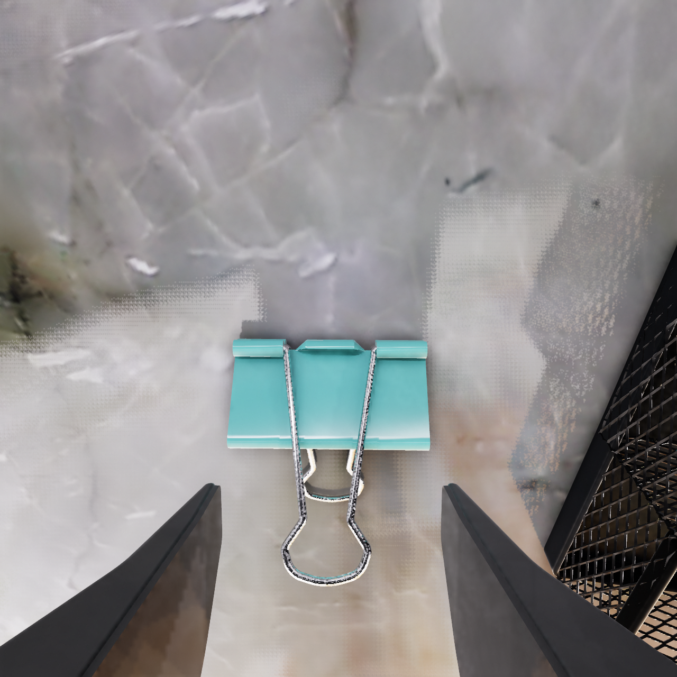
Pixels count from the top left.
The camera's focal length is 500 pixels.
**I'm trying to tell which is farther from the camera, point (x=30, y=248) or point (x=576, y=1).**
Point (x=30, y=248).

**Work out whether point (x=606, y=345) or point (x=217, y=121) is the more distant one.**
Point (x=606, y=345).

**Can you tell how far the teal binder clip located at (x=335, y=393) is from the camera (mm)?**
124 mm.

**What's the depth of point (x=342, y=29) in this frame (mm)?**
101 mm.

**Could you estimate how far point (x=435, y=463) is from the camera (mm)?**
151 mm.

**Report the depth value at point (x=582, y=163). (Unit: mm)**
112 mm.

